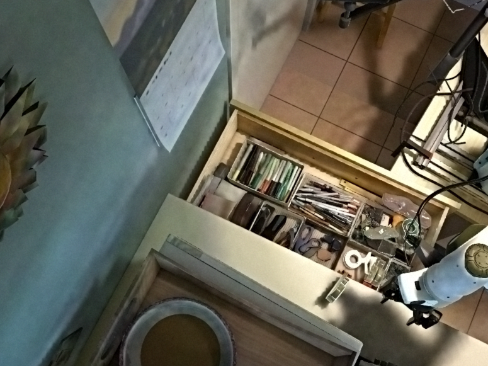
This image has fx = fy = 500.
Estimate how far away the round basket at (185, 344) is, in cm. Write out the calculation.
Actual span ~ 25.1 cm
Opposite edges: (119, 357), (236, 357)
Span in pixels = 236 - 119 = 117 px
Depth = focal length * actual span / span in pixels = 500 * 25.1 / 117 = 107.3 cm
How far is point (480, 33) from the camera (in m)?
1.737
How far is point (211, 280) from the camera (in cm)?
115.8
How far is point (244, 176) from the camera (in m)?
1.740
